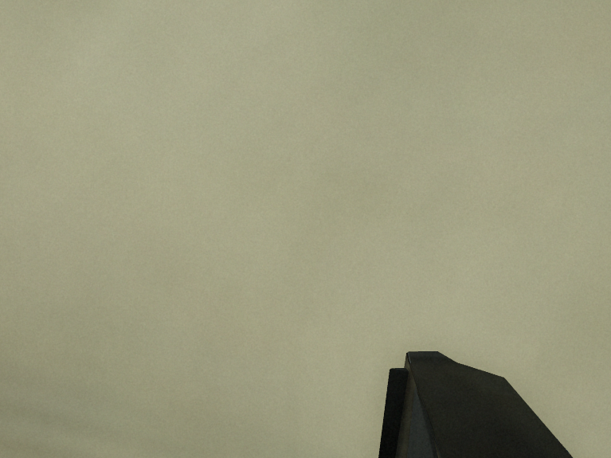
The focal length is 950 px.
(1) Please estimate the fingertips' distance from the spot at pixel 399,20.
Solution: 7.3 centimetres
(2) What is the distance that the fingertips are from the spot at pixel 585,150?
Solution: 7.6 centimetres
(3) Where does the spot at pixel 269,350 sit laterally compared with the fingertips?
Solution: 1.7 centimetres to the right
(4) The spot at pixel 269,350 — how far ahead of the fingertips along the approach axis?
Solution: 4.3 centimetres
